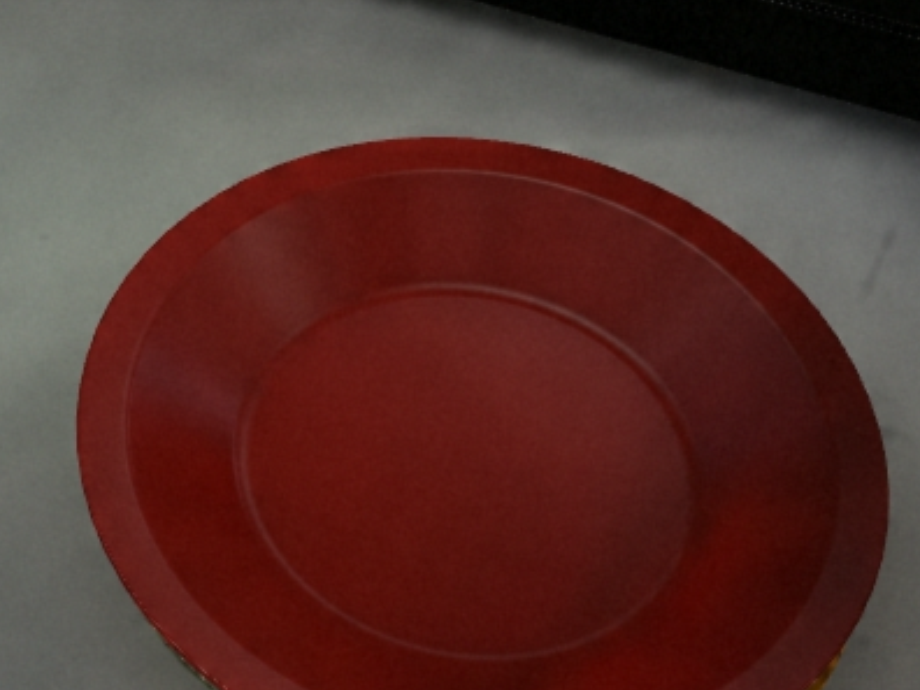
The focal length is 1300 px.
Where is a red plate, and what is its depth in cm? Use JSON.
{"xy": [605, 400], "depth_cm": 31.3}
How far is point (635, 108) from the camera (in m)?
0.427
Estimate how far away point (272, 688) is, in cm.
24.5
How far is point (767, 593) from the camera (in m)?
0.268
